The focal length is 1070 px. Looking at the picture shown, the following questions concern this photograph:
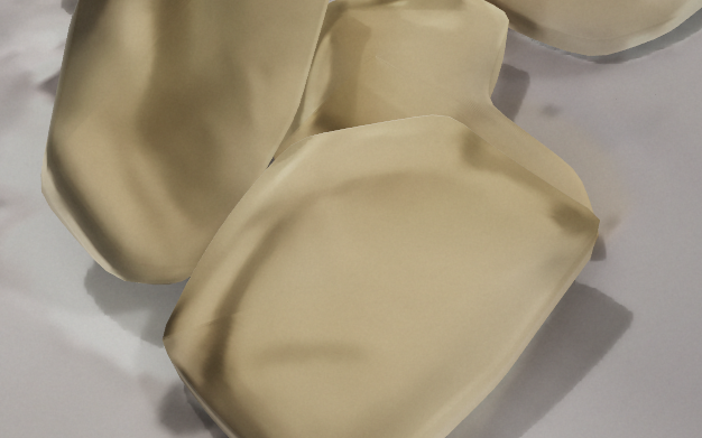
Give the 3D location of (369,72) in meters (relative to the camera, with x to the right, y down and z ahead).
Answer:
(0.005, -0.038, 0.275)

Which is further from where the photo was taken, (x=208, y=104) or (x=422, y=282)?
(x=208, y=104)

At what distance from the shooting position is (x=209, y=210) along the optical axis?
0.240 metres

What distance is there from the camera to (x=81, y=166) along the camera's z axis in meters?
0.232

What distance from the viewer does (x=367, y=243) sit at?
219mm

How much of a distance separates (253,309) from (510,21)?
162 millimetres

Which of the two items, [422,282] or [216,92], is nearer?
[422,282]

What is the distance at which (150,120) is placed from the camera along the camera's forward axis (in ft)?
0.781

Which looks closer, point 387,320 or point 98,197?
point 387,320

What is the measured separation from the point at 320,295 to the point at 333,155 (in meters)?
0.046

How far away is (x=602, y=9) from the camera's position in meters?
0.326

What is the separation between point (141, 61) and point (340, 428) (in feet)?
0.311

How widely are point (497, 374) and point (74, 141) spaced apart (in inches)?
4.06

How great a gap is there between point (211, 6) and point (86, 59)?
0.031 meters

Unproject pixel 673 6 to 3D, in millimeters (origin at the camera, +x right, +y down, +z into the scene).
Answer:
(100, -66, 332)

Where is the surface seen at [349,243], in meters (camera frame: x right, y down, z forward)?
(0.000, 0.005, 0.219)

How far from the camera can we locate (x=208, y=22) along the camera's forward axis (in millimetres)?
238

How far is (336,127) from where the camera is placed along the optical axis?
267mm

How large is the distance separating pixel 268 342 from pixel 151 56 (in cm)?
7.3

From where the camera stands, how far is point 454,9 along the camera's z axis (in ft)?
1.013

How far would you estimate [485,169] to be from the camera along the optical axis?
242mm
